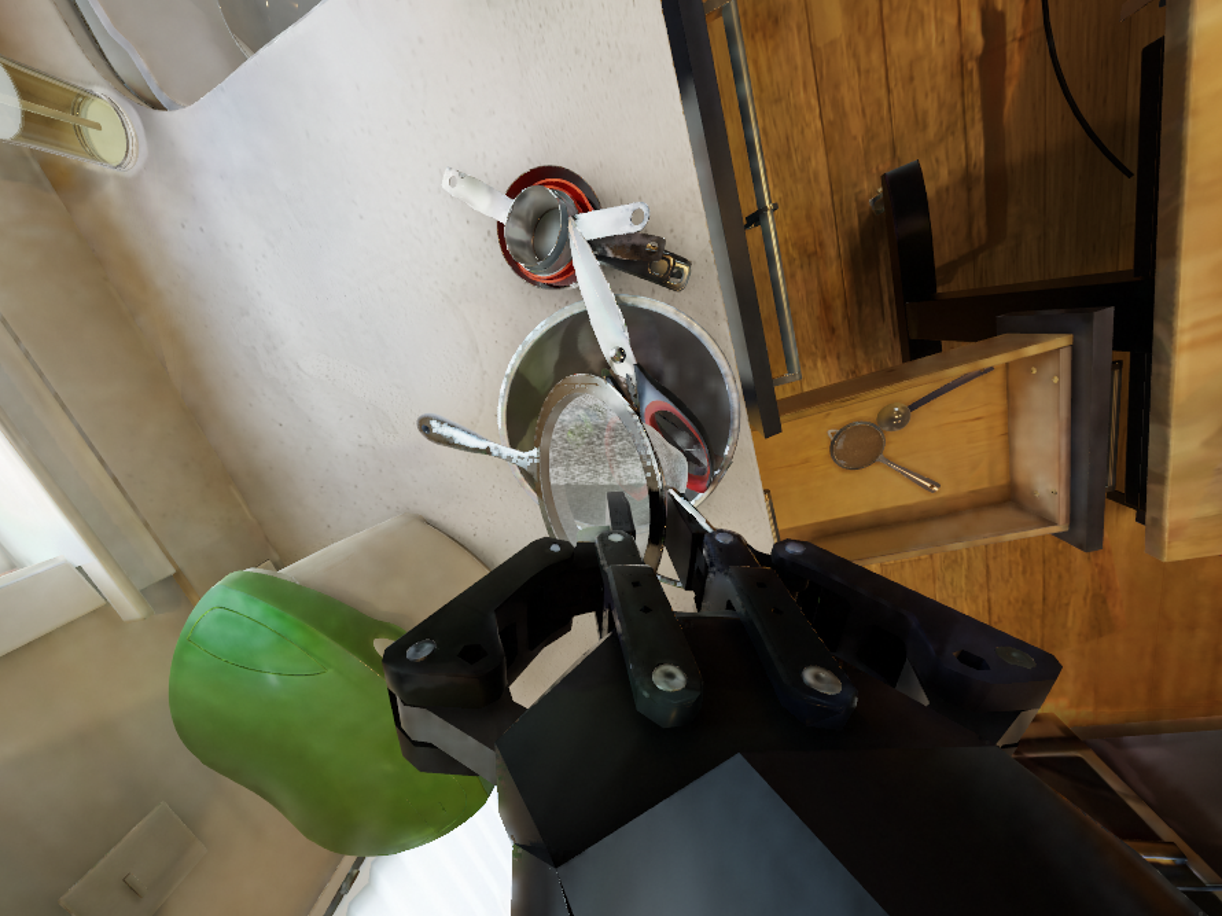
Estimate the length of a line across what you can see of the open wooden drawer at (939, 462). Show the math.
Actual size: about 28.3 cm
Opposite edges: (933, 354), (945, 551)
Apparent size = sqrt((945 - 933)^2 + (551 - 354)^2) = 197 px
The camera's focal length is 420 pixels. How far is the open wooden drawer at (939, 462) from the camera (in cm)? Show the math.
Distance from the camera = focal length * actual size / apparent size = 420 * 28.3 / 197 = 60.3 cm
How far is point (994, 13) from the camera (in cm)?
87.5
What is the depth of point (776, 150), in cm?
102.4
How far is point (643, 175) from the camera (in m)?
0.346
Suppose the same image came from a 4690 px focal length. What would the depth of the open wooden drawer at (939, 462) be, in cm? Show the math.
Distance from the camera = focal length * actual size / apparent size = 4690 * 28.3 / 197 = 673.7 cm
